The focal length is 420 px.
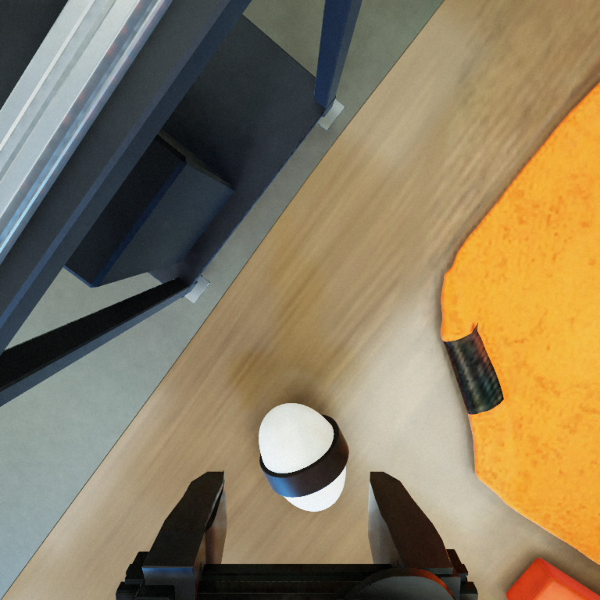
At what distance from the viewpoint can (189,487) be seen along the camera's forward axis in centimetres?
14.9

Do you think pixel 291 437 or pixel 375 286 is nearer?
pixel 291 437

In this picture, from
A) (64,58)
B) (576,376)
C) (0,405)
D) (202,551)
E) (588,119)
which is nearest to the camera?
(202,551)

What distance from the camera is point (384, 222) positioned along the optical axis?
0.642ft

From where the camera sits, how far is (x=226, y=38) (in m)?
0.706

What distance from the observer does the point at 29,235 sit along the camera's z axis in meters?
0.182

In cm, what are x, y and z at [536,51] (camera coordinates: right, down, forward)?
(10.2, -10.7, 18.4)

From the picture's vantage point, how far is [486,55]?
0.184 metres

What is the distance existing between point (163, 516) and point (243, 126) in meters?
0.656

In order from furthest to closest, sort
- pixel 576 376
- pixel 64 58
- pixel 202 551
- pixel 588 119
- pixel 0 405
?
pixel 0 405 > pixel 576 376 > pixel 588 119 > pixel 64 58 > pixel 202 551

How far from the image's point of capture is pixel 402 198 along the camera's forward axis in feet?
0.636

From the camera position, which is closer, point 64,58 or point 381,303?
point 64,58

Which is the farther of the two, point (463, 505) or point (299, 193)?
point (463, 505)

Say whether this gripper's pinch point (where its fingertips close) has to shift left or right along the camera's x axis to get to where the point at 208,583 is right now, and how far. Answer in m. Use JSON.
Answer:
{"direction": "left", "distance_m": 0.025}

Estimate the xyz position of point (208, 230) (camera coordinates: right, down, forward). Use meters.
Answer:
(-0.165, -0.125, 0.760)

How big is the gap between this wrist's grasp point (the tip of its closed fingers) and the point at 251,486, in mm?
63

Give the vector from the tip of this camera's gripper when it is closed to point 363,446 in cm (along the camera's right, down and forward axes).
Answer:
(3.3, -0.3, 5.1)

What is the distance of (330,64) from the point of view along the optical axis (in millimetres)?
537

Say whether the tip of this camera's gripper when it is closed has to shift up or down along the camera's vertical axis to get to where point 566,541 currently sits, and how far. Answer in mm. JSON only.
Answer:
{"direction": "down", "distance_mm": 49}

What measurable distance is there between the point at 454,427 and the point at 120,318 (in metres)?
0.395

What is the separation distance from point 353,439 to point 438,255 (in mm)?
100

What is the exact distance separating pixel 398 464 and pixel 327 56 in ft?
1.613

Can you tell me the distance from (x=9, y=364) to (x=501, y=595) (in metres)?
0.348

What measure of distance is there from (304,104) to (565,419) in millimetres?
659

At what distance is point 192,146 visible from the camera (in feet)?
2.413

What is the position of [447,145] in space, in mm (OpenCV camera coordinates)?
(66, -69, 190)

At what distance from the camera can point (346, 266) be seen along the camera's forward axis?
19.9cm
